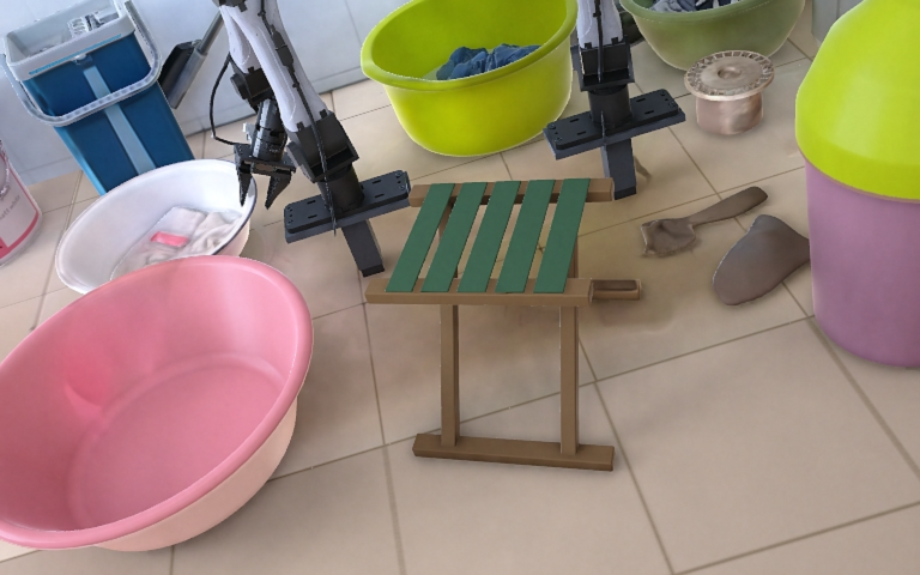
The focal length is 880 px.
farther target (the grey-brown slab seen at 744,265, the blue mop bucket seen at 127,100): the blue mop bucket
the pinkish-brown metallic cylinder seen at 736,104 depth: 1.48m
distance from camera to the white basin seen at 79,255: 1.58m
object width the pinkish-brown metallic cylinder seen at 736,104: 0.14m
